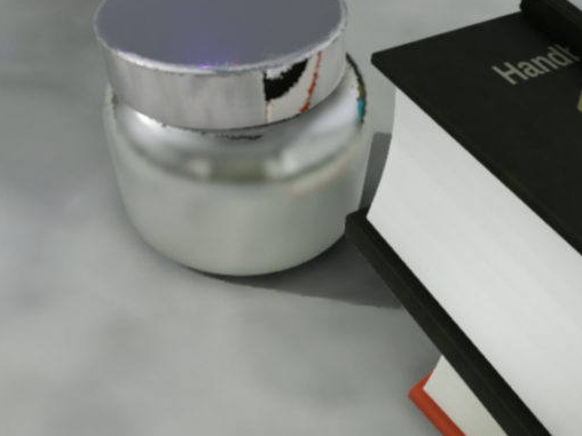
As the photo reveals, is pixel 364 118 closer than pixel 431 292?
No

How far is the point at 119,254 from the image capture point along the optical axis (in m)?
0.170

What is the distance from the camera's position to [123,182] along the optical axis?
158 millimetres

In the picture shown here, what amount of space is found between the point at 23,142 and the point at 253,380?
0.116 meters

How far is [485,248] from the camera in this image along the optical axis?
3.72 inches

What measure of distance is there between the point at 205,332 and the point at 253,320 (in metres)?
0.013

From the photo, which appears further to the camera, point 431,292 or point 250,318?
point 250,318

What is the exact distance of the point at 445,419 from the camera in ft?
0.442

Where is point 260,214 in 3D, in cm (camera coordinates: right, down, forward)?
(-0.7, -0.1, 14.3)

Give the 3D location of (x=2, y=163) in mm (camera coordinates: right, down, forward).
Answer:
(-92, -18, 192)

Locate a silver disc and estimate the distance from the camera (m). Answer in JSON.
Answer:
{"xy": [185, 62], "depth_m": 0.127}

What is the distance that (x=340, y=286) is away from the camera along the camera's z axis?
165 mm

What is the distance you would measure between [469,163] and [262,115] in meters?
0.059

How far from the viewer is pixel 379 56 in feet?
0.302

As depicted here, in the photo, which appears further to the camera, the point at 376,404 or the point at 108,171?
the point at 108,171

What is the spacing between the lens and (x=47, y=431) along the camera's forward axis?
5.37 inches

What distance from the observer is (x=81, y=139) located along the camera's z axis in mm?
201

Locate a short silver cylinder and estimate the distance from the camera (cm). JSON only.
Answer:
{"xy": [244, 224], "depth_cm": 14.6}

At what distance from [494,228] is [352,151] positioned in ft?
0.205
